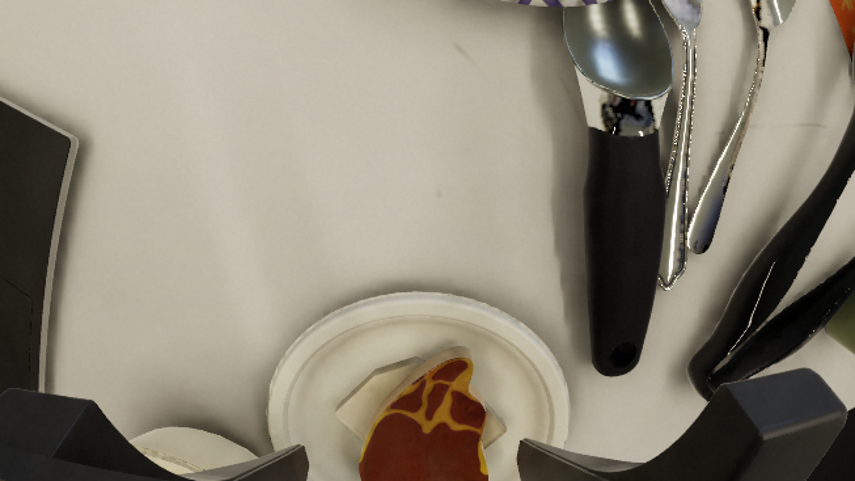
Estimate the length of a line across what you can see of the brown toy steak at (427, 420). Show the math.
Physical span ≈ 5.4 cm
Edges: (369, 426), (486, 415)
Span in pixels = √((486 − 369)² + (426 − 415)²) = 118 px
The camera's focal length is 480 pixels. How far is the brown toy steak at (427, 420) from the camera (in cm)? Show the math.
Distance = focal length × physical span / span in pixels = 480 × 5.4 / 118 = 22.0 cm
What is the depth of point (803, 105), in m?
0.178
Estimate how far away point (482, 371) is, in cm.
22.1
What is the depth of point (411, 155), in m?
0.195
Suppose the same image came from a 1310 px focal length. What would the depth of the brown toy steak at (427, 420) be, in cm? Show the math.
Distance = focal length × physical span / span in pixels = 1310 × 5.4 / 118 = 59.9 cm
